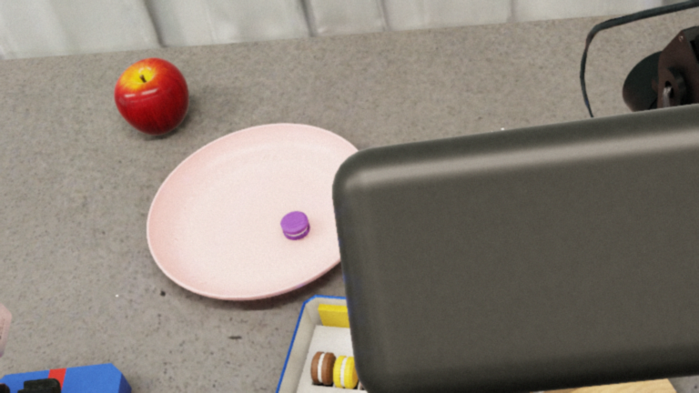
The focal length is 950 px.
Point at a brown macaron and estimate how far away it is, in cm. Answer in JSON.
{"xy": [324, 370], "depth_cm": 81.3}
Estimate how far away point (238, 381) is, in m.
0.86
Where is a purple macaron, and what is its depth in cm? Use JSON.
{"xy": [291, 221], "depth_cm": 94.4}
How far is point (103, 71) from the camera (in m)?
1.22
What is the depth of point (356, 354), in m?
0.38
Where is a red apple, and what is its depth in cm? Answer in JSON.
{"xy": [139, 102], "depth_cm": 104.9}
